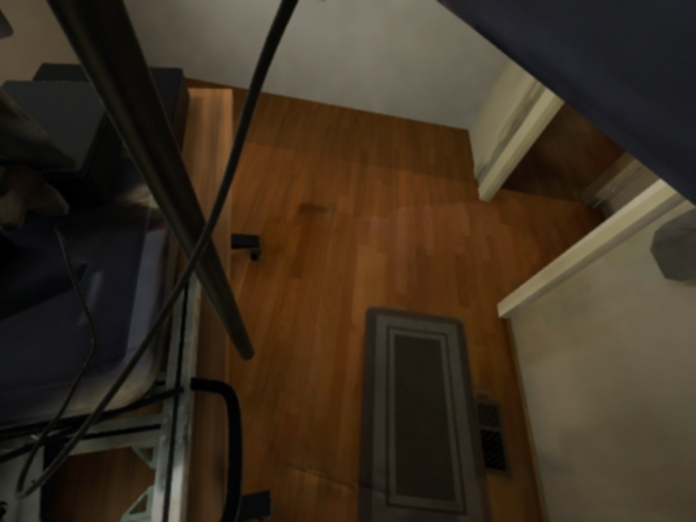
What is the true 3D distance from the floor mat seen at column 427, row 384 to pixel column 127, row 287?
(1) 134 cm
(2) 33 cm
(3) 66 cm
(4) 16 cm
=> (1)
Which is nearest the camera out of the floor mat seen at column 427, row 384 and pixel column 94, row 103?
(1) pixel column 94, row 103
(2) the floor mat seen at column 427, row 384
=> (1)
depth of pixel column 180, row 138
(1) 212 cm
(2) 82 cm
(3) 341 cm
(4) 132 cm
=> (2)
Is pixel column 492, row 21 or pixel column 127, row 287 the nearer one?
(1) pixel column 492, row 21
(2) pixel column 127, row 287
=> (1)
